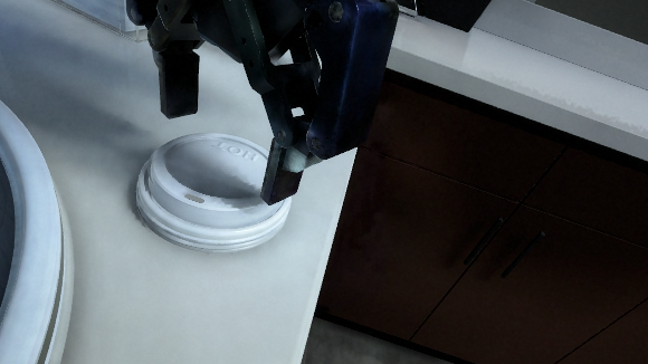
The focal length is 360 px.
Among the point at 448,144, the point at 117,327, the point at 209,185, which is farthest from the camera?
the point at 448,144

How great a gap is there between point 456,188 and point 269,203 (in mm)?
707

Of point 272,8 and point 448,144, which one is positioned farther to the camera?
point 448,144

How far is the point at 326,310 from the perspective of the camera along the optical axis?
1.145m

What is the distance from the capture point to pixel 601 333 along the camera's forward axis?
965 millimetres

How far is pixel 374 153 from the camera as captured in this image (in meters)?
0.806

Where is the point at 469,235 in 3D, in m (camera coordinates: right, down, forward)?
(0.355, 0.130, 0.874)

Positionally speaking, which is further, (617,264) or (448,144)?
(617,264)

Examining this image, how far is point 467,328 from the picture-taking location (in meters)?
1.061

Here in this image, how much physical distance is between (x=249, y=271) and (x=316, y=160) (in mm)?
75

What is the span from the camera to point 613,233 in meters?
0.795

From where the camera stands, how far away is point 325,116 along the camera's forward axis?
138 mm

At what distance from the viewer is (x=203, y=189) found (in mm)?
208

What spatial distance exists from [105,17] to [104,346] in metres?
0.364

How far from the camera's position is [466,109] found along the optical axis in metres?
0.715

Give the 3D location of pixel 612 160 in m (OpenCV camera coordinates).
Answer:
(0.566, -0.042, 0.710)

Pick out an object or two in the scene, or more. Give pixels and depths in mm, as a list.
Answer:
- cup lid [209, 173]: 214 mm

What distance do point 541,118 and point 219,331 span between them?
27.92 inches
